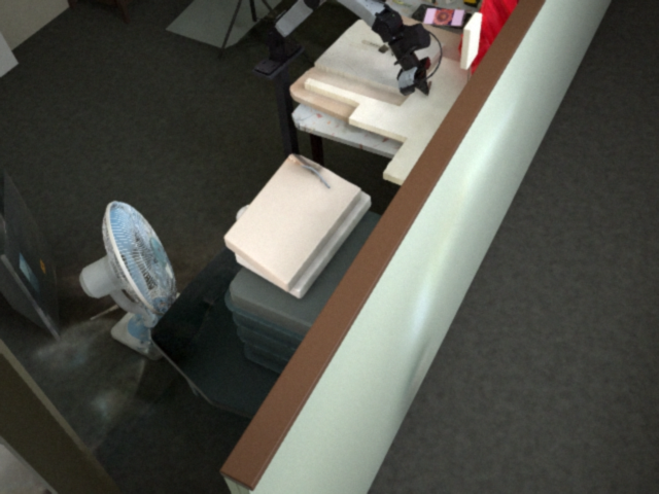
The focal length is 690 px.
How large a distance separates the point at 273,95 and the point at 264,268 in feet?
6.188

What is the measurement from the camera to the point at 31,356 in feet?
8.240

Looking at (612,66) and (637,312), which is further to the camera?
(612,66)

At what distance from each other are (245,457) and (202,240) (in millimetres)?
1740

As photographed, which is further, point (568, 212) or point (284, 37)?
point (568, 212)

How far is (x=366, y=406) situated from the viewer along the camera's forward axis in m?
1.716

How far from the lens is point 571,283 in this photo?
2568 mm

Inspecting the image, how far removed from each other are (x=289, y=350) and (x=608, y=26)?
2.738 meters

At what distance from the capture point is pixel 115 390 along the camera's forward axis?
7.877ft

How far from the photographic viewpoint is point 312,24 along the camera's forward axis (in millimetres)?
3766

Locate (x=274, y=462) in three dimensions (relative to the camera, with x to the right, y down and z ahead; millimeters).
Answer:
(-97, 380, 1223)

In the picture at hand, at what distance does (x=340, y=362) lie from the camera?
1.386 meters

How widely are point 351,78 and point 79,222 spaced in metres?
1.357

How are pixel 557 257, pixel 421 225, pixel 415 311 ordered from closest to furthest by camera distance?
pixel 421 225 → pixel 415 311 → pixel 557 257

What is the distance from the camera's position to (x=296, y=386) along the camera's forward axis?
124.1 cm

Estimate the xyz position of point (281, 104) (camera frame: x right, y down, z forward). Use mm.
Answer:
(-179, -534, 2601)

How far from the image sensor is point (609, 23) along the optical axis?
11.811 feet
